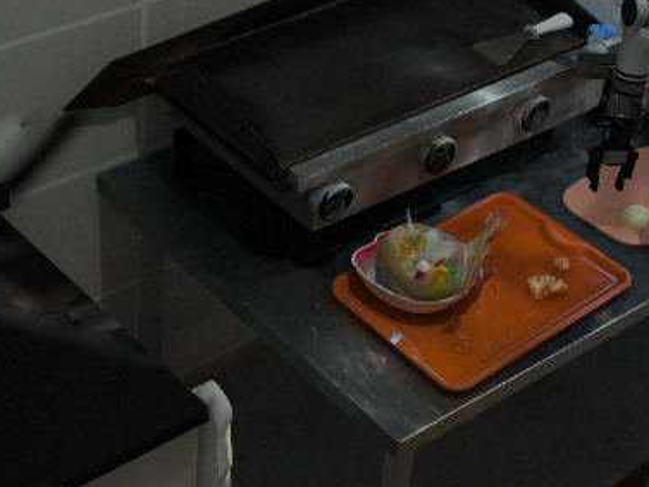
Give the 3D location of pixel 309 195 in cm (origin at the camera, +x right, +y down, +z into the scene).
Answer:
(-2.6, -8.2, 259.4)

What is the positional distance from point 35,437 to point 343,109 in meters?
0.800

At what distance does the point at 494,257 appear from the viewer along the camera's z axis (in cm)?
278.0

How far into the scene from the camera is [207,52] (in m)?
2.837

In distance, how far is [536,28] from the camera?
2949 mm

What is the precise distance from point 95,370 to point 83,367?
0.021m

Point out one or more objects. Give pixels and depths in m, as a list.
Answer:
- flat top griddle [341, 49]: 2.870 m

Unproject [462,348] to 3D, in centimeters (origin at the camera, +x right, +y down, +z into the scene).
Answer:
(23.2, 17.7, 257.8)

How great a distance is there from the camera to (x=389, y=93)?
2764mm

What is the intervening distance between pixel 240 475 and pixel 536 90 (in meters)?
1.009

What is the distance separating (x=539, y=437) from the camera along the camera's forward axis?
332.3 cm

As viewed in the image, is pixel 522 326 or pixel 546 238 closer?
pixel 522 326

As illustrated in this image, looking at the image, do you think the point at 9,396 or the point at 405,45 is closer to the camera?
the point at 9,396

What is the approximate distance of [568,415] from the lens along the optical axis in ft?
11.108

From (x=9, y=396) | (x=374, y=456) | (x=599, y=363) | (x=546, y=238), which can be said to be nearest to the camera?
(x=9, y=396)

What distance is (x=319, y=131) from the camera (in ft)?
8.691

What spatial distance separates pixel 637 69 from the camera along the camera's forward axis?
2581mm

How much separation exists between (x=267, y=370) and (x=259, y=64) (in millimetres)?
868
